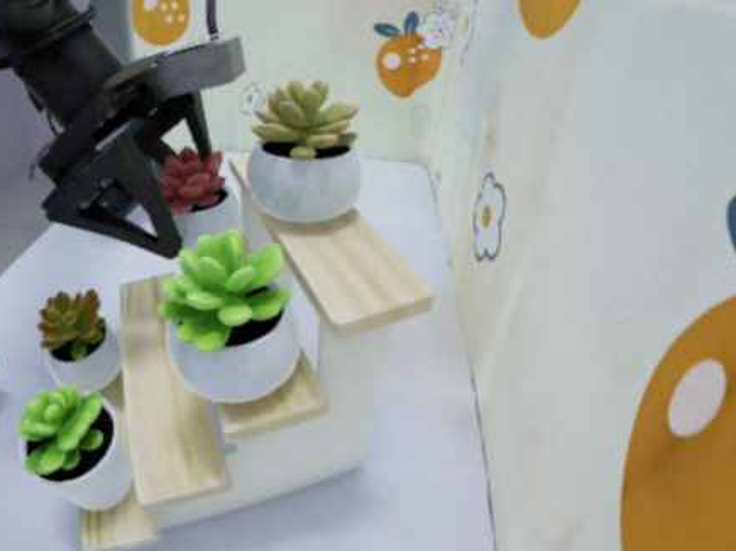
How far is the orange-brown succulent at (68, 327) from me, looking through this camera? [cm] Digits only.
24.9
Let me know whether the green succulent at (212, 343) is farther from the camera than 25 centimetres.
nope
Please report the distance between the lens and the point at (129, 387). [cm] Digits only.
23.2
